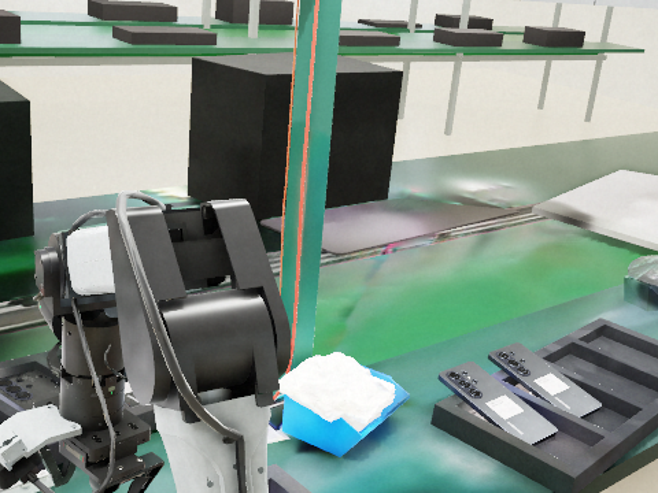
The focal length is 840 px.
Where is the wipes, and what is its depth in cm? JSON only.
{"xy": [328, 384], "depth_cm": 111.9}
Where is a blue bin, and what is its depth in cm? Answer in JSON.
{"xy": [340, 432], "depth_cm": 106.7}
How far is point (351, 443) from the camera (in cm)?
106.3
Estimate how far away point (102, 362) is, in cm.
74.9
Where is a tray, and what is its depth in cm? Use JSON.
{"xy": [590, 354], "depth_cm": 139.1}
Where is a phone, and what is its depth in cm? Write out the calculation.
Position in the image: (524, 370)
Edge pixels: (500, 349), (589, 415)
Apparent size = sqrt((589 - 500)**2 + (415 - 349)**2) = 111 px
True size ~ 16.9 cm
Depth = focal length * true size / apparent size = 840 * 16.9 / 111 = 127.9 cm
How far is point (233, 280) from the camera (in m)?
0.580
